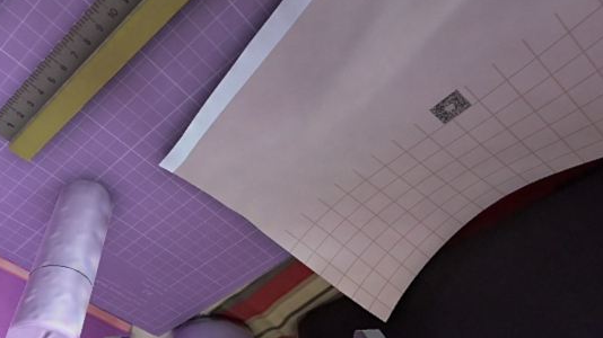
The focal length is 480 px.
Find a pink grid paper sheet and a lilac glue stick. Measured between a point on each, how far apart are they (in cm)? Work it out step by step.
Pink grid paper sheet: at (533, 36), depth ~ 22.8 cm
Lilac glue stick: at (70, 223), depth ~ 26.5 cm
Gap in the image plane ~ 25.2 cm
Depth gap = 26.5 - 22.8 = 3.7 cm
Distance = sqrt(gap in the image plane**2 + depth gap**2) = sqrt(25.2**2 + 3.7**2) = 25.5 cm
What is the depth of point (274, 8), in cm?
22.8
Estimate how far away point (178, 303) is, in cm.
38.6
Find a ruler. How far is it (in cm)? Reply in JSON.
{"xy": [142, 10], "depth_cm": 21.6}
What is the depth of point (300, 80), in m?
0.249
